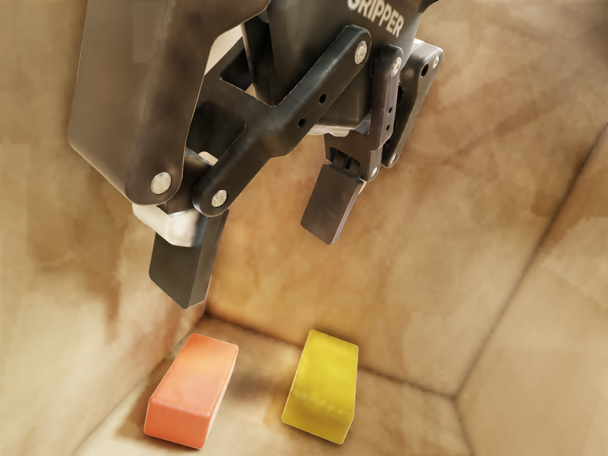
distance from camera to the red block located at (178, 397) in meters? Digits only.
0.162
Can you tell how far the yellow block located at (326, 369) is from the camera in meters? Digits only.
0.210
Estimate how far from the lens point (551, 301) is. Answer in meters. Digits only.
0.186
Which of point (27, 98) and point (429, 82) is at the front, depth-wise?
point (27, 98)
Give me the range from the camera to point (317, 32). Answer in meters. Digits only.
0.091
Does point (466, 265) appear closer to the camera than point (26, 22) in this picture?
No
